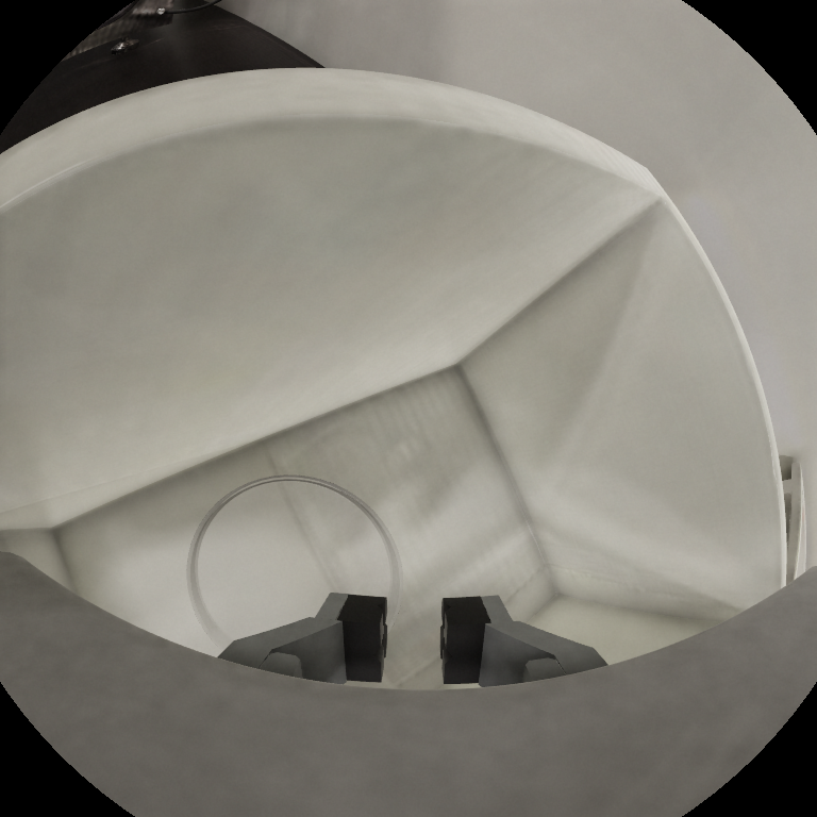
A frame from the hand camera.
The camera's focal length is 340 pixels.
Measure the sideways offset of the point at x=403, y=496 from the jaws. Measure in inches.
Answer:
0.2 inches left, more or less.
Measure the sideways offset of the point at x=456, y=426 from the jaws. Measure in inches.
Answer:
0.7 inches right, more or less.
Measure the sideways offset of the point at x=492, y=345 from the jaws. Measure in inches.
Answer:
1.2 inches right, more or less.
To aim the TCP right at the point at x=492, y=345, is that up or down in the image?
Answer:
Go up.
